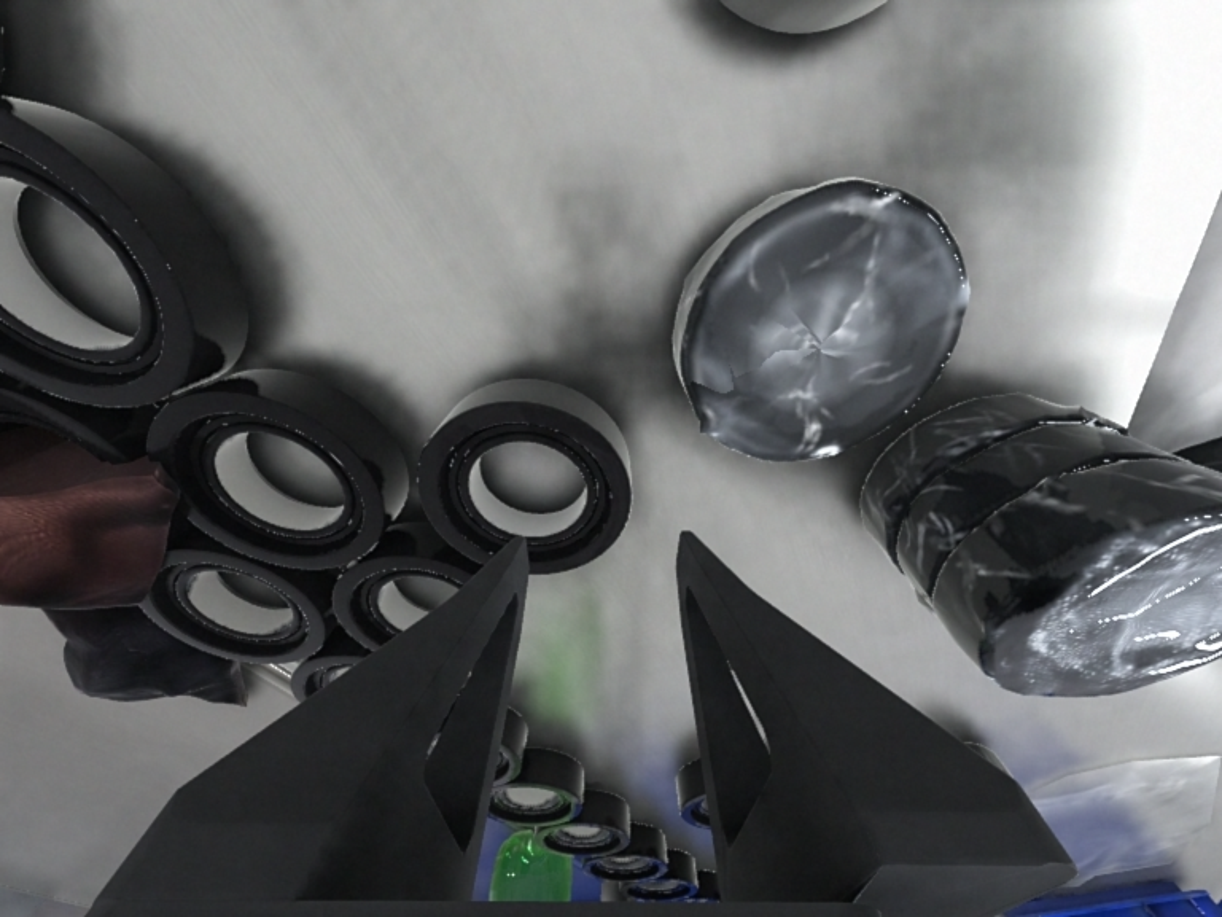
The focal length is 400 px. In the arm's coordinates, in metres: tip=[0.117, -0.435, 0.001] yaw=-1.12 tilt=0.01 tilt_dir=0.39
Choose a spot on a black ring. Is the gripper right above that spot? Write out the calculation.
Black ring: at (280, 527)
Where the gripper would land: (603, 491)
Gap right in the picture ≈ -0.120 m
Gap up in the picture ≈ -0.020 m
Picture right, in the arm's axes = (cos(yaw), sin(yaw)) = (cos(-1.12), sin(-1.12)) = (0.436, -0.900)
Picture up, in the arm's axes = (-sin(yaw), cos(yaw)) = (0.900, 0.436)
Move = gap right × picture right + gap up × picture up = -0.120 × (0.436, -0.900) + (-0.020) × (0.900, 0.436) = (-0.070, 0.099) m
New position = tip + move = (0.117, -0.435) + (-0.070, 0.099) = (0.047, -0.336) m
Length of the move = √((-0.070)² + 0.099²) = 0.121 m
Lined up (within 0.02 m)? 0.121 ≥ 0.02, so no
